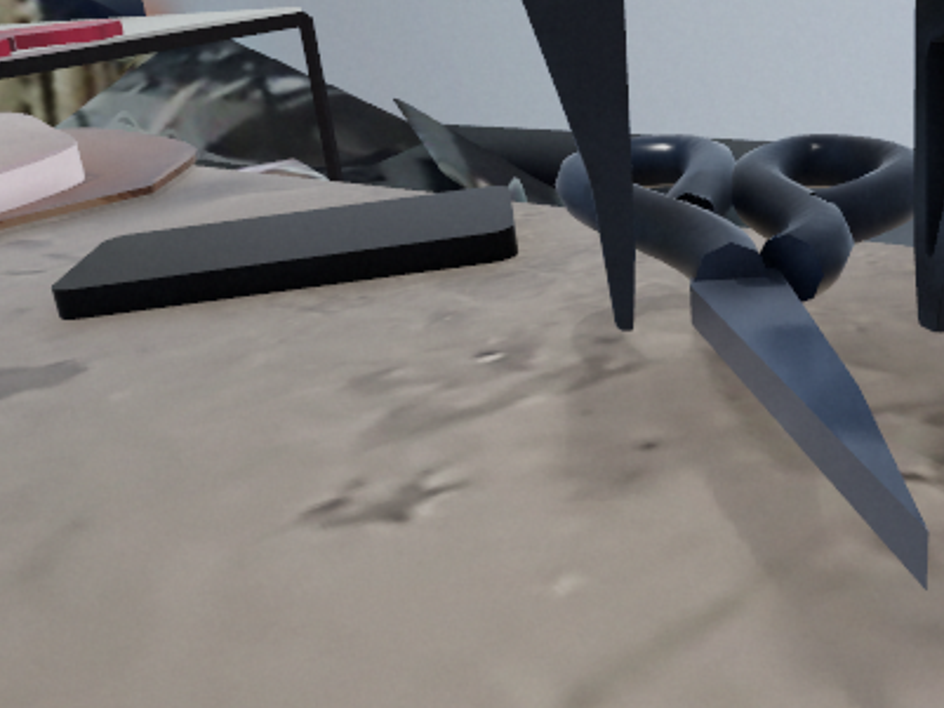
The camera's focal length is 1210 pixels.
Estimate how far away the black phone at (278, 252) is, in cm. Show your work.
True size ≈ 16.5 cm
Edge pixels: (54, 283), (513, 221)
Size in the image = √((513 − 54)² + (283 − 221)²) = 463 px
Depth = focal length × true size / size in the image = 1210 × 16.5 / 463 = 43.1 cm
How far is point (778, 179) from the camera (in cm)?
28.3
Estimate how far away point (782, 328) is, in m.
0.21
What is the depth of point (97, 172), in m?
0.69
